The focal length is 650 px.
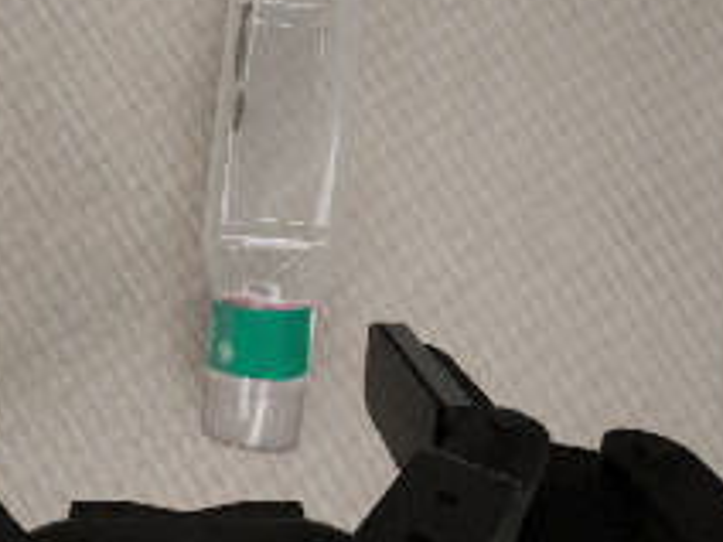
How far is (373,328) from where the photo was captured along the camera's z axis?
0.152 meters

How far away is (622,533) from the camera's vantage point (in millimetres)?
114

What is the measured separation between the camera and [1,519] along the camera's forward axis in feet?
0.226

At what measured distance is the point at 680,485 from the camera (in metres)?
0.108

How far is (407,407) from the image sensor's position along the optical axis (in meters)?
0.134

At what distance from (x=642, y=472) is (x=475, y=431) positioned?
0.069 feet

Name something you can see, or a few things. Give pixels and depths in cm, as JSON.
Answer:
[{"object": "clear empty plastic bottle", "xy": [312, 107], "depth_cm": 25.8}]

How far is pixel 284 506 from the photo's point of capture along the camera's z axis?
0.091 metres

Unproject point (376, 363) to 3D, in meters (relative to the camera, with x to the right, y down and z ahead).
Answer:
(0.000, 0.019, 0.150)

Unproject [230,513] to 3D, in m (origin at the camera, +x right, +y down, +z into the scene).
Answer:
(-0.019, 0.032, 0.088)

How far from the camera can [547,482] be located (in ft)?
0.370

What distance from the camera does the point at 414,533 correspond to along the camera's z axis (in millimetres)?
81
